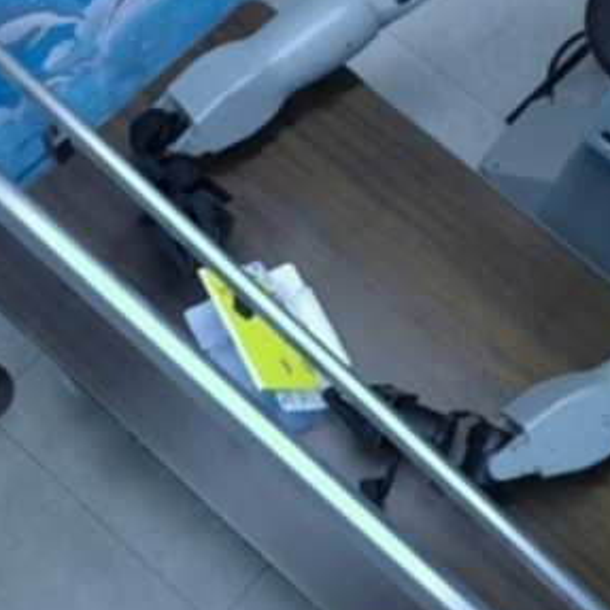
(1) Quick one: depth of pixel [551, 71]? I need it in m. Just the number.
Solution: 2.35
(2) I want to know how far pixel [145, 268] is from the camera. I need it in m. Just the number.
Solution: 1.57
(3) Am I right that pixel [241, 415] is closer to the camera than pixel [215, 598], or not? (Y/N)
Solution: Y.
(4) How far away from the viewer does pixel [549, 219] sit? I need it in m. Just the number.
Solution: 1.68
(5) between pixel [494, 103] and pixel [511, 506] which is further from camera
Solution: pixel [494, 103]
